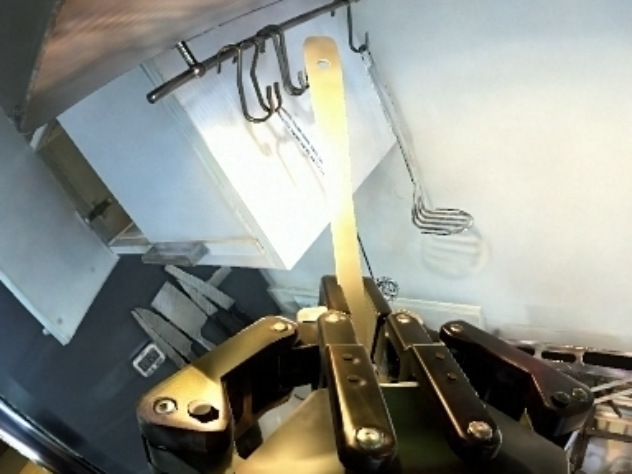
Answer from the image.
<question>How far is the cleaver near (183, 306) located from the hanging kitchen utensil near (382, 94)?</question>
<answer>I get 76.9 centimeters.</answer>
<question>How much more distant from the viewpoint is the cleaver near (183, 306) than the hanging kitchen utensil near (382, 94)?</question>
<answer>51.8 centimeters, approximately.</answer>
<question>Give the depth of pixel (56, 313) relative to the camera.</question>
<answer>About 59.0 centimeters from the camera.</answer>
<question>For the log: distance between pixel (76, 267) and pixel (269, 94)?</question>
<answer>62.7 centimeters or so.</answer>
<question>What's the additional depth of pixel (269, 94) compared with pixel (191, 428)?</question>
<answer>It's 23.2 centimeters deeper.</answer>
